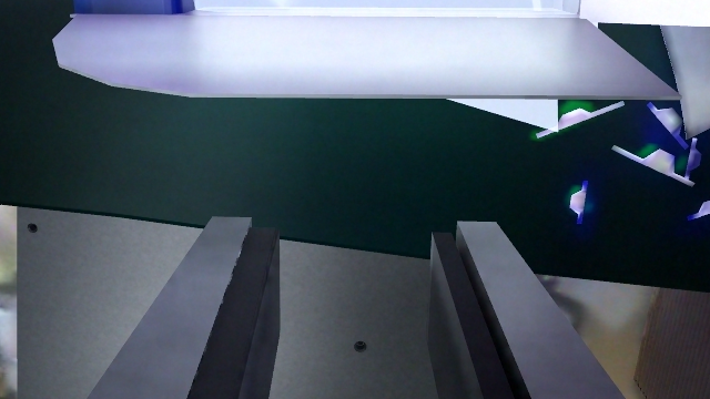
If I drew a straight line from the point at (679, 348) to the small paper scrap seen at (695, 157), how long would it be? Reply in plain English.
A straight line from the point at (679, 348) to the small paper scrap seen at (695, 157) would be 803 millimetres long.

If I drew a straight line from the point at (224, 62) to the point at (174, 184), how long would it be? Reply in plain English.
A straight line from the point at (224, 62) to the point at (174, 184) would be 280 millimetres long.

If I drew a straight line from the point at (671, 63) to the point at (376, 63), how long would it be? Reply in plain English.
A straight line from the point at (671, 63) to the point at (376, 63) would be 290 millimetres long.

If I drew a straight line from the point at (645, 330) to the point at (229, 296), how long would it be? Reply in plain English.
A straight line from the point at (645, 330) to the point at (229, 296) would be 1224 millimetres long.

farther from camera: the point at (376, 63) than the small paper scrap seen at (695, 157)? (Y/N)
N.

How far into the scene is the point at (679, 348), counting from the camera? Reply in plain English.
Looking through the camera, the point at (679, 348) is about 1059 millimetres away.

